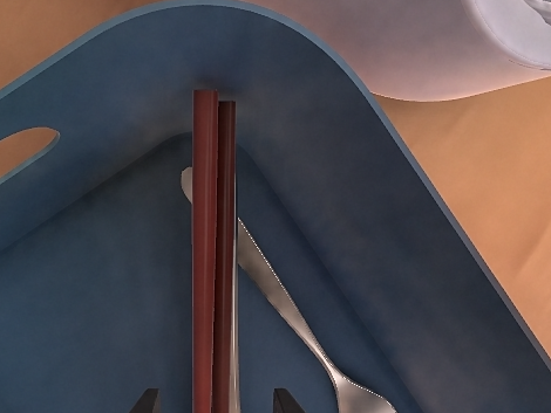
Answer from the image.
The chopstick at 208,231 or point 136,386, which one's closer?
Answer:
the chopstick at 208,231
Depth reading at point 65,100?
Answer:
7.1 centimetres
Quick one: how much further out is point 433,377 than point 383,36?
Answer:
4.1 centimetres
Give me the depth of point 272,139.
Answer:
12.6 centimetres
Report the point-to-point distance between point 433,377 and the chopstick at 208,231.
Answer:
9.0 centimetres
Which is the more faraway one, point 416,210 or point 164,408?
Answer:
point 164,408
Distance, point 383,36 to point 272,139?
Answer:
4.3 centimetres
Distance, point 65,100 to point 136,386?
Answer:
13.6 centimetres
